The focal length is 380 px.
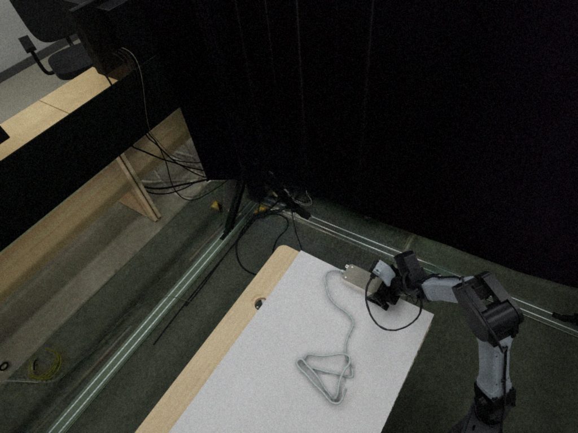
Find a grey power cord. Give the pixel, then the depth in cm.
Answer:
(336, 397), 107.2 cm

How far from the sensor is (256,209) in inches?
95.25

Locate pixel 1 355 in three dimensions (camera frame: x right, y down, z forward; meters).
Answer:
(-1.506, 0.730, 1.986)

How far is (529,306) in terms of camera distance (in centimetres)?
181.2

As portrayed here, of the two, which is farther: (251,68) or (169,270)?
(169,270)

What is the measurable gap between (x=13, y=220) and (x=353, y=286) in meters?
1.50

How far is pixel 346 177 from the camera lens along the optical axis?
2.19m

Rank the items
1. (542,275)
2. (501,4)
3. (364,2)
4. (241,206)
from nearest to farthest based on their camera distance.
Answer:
(501,4)
(364,2)
(542,275)
(241,206)

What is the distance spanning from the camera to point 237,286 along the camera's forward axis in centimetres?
208.7

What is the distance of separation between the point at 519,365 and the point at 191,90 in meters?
2.10

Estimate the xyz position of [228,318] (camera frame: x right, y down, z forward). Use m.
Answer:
(-0.206, 0.351, 1.297)

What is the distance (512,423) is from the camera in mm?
1540

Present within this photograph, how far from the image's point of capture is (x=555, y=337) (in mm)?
1731

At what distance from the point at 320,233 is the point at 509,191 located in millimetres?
1007

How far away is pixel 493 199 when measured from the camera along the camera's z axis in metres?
1.68

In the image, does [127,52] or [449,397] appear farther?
[127,52]

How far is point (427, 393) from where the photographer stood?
5.401 feet

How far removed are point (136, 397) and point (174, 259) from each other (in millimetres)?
759
